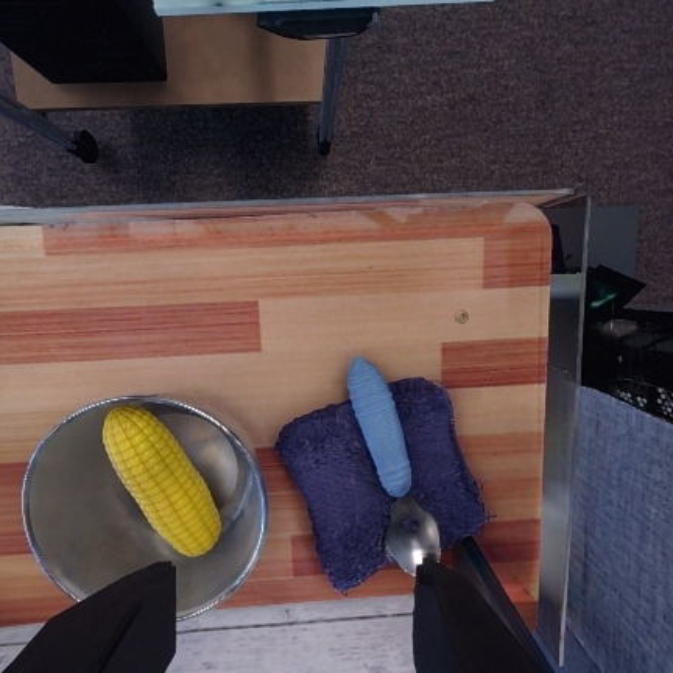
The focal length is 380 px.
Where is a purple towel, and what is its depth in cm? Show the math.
Pixel: (338, 472)
Opposite edges: (310, 413), (374, 573)
Apparent size = √((374 − 310)² + (573 − 413)²) = 172 px
True size ≈ 10.5 cm
Distance = focal length × true size / apparent size = 380 × 10.5 / 172 = 23.2 cm
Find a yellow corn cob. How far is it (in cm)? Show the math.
Pixel: (169, 491)
Opposite edges: (114, 408), (208, 549)
Apparent size = √((208 − 114)² + (549 − 408)²) = 169 px
True size ≈ 9.3 cm
Distance = focal length × true size / apparent size = 380 × 9.3 / 169 = 20.9 cm
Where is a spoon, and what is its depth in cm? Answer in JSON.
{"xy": [368, 380], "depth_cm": 21.1}
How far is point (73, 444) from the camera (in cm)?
19.7
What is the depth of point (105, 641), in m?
0.062
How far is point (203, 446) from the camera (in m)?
0.226
